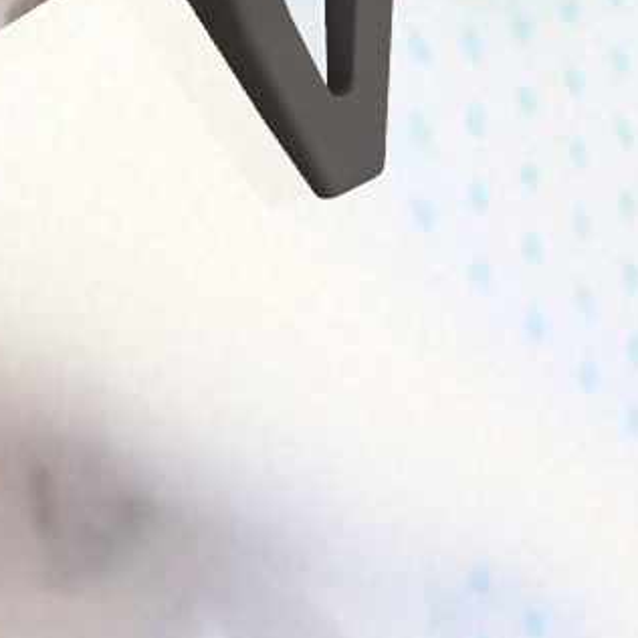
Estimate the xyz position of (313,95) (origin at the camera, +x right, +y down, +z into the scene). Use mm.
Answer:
(-1, -35, 398)

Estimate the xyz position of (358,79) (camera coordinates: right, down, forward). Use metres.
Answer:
(0.006, -0.038, 0.406)

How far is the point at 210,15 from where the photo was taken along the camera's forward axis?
1.270 feet

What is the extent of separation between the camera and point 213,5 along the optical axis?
0.385 metres

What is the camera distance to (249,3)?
1.262 feet

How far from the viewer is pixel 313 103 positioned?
1.306ft

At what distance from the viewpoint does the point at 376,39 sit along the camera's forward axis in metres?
0.408

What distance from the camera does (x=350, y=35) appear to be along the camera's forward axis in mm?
405

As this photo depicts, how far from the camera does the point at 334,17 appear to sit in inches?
16.06

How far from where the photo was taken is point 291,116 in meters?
0.395

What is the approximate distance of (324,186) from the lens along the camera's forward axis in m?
0.402

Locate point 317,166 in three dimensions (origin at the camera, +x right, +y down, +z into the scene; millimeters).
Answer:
(0, -24, 400)
